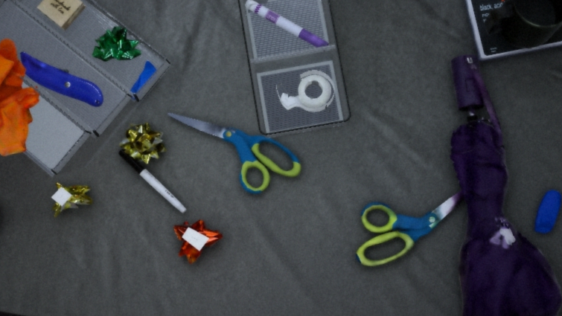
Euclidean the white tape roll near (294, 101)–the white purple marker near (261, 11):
0.5 ft
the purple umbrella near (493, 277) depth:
3.6 ft
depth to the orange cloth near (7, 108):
3.7 ft
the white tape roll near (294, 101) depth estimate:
4.0 ft
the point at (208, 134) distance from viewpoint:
4.0 ft
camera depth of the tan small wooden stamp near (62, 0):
4.0 ft
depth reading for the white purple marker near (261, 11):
4.0 ft
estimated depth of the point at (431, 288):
3.8 ft
